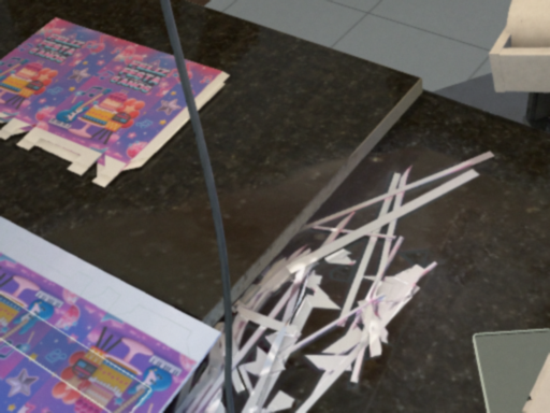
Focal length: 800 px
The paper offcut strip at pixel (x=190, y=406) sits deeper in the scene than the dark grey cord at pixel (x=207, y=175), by 338 mm.
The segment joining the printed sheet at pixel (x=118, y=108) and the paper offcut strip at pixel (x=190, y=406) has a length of 379 mm.
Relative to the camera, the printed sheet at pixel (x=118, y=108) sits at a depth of 917 mm.
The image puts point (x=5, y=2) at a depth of 1123 mm.
